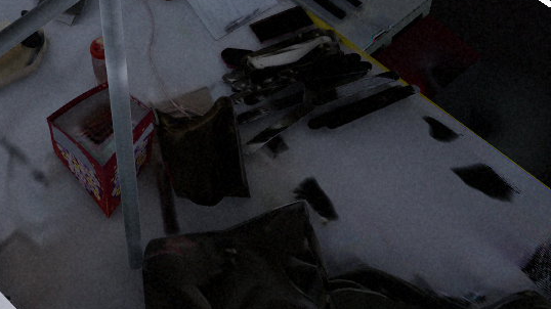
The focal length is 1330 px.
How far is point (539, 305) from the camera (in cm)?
311.4
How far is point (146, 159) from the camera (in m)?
3.454
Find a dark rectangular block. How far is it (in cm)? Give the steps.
Pixel: (271, 26)
Endpoints: (254, 34), (308, 15)
Size in the image = √((308 - 254)² + (34 - 15)²) = 57 px
Real size ≈ 16.9 cm
Distance = focal length × real size / size in the image = 1330 × 16.9 / 57 = 394.3 cm
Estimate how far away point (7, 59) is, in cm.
363.7
